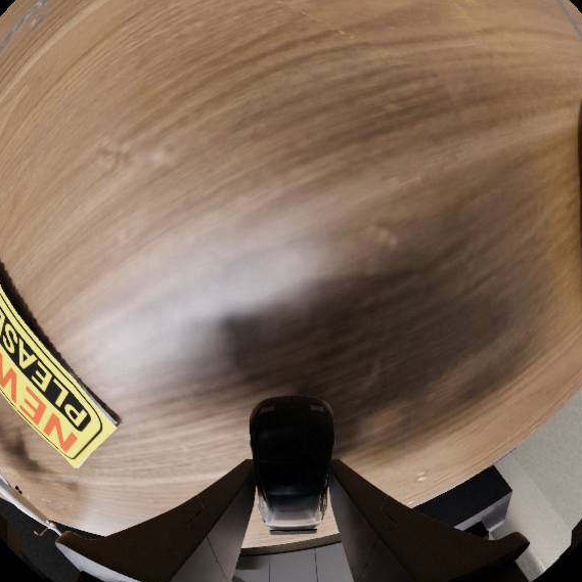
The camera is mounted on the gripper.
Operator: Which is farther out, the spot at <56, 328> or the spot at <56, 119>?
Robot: the spot at <56, 328>
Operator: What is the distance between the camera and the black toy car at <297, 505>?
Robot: 3.0 inches
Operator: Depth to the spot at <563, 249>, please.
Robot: 3.9 inches
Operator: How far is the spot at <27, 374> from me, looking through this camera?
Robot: 4.2 inches
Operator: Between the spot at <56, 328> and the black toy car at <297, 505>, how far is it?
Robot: 5.6 inches
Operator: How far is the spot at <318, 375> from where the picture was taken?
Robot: 4.4 inches
